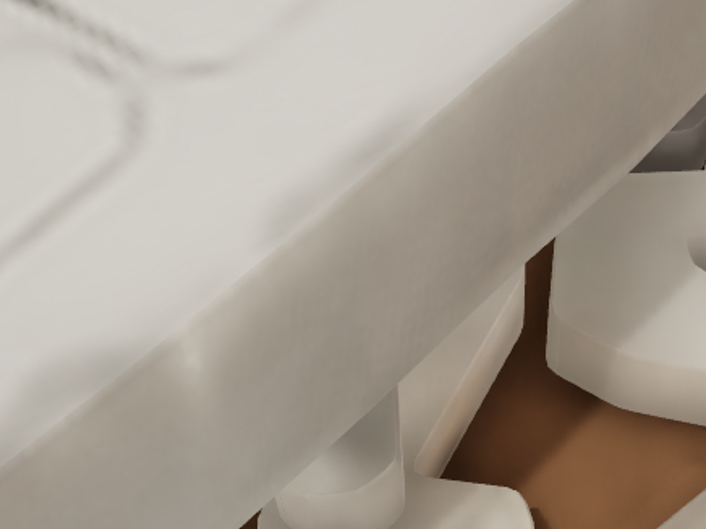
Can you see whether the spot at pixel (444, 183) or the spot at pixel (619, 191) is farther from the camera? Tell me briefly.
The spot at pixel (619, 191), I'd say.
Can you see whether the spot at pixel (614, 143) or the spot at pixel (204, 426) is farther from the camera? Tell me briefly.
The spot at pixel (614, 143), I'd say.
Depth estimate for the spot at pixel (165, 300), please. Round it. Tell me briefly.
The camera is 0.08 m from the spot at pixel (165, 300).
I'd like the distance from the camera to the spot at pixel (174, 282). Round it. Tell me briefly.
0.08 m, roughly.
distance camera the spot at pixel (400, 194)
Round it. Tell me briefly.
0.09 m from the camera.
